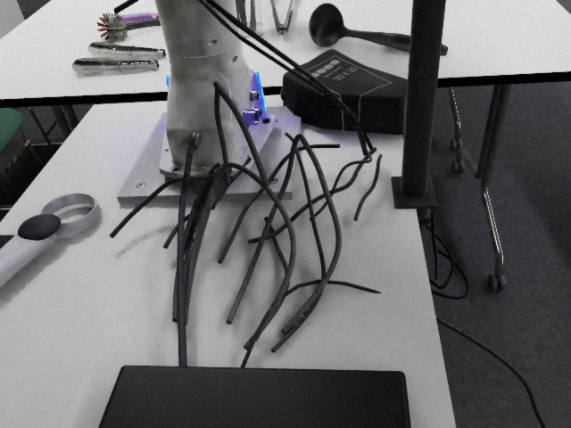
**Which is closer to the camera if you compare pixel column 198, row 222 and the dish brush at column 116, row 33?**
Pixel column 198, row 222.

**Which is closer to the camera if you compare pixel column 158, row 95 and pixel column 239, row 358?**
Pixel column 239, row 358.

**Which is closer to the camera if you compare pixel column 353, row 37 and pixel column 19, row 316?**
Pixel column 19, row 316.

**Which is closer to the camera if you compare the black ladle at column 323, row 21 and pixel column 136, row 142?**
Pixel column 136, row 142.

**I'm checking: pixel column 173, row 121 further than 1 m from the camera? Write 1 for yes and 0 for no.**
0

